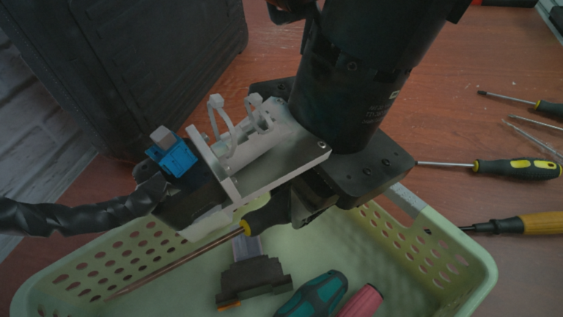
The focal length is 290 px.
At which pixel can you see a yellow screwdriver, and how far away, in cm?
(532, 227), 28.8 cm

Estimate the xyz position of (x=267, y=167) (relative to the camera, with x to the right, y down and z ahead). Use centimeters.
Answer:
(-0.8, 0.5, 15.4)

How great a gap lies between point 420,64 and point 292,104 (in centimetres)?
44.9

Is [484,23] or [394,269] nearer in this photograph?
[394,269]

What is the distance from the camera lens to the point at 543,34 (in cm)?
55.5

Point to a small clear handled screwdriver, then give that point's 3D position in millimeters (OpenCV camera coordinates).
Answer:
[547,150], at (329, -10, 360)

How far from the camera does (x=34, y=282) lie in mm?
221

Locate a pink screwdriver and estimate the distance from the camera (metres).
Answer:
[366, 300], 0.248 metres

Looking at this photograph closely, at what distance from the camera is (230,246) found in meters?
0.32

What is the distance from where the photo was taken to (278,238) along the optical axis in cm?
31.6

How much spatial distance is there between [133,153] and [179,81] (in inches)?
4.78

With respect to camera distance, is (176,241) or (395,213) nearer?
(176,241)

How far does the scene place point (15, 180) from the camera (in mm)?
372

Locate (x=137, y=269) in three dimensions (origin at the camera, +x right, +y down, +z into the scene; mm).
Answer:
(-139, 107, 280)

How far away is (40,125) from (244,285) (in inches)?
14.12

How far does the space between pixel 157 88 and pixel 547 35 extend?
0.70 metres

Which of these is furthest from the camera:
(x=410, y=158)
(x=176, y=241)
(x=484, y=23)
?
(x=484, y=23)

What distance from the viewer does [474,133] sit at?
0.40 m

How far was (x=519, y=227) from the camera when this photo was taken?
291 millimetres

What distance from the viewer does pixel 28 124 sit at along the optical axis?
1.248ft
